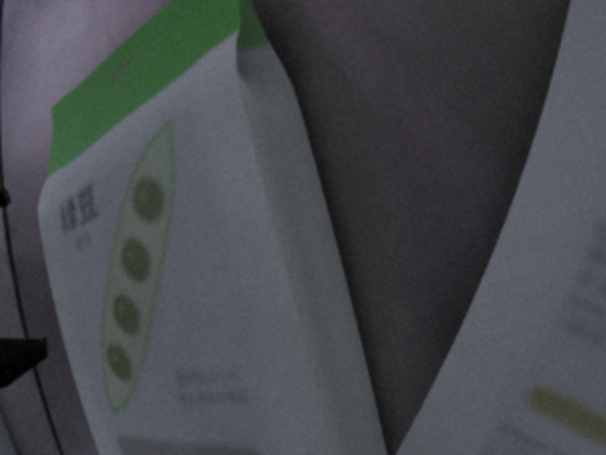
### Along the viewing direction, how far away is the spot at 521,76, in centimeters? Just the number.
11.0

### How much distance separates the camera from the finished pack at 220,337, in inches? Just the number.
4.9

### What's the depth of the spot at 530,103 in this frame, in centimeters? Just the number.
10.9

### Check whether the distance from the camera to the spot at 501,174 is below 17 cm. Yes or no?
Yes.

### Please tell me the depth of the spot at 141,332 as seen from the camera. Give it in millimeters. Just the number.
143

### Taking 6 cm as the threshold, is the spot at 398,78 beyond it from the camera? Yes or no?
Yes.

